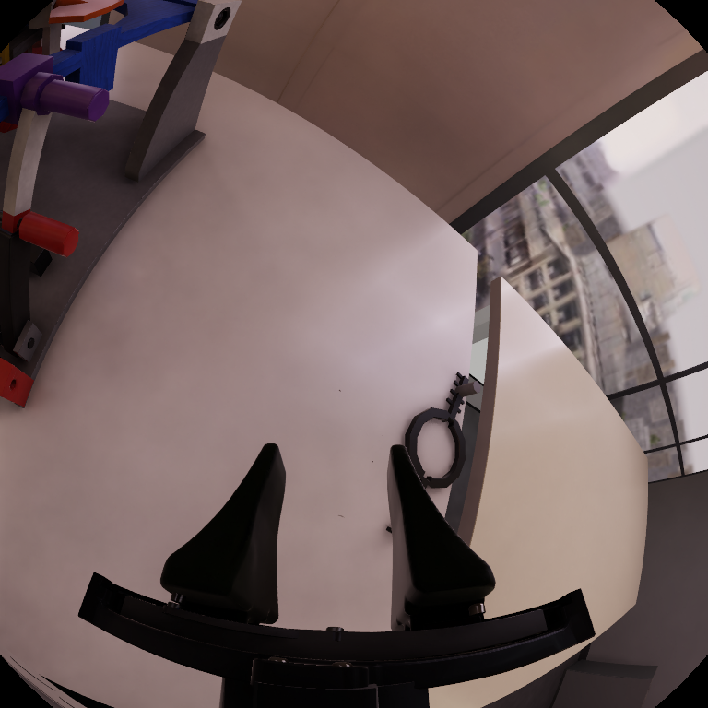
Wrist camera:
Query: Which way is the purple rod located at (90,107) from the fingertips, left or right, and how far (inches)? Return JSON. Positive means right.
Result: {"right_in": -4.2}
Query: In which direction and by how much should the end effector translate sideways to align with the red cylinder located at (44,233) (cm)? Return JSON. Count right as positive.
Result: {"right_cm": -15.3}
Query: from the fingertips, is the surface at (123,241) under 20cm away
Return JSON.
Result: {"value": false}
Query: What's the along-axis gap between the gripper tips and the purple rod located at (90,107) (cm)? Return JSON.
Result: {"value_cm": 3.4}
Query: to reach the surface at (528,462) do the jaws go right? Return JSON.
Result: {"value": true}
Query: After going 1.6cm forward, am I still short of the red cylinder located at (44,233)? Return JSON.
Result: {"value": true}
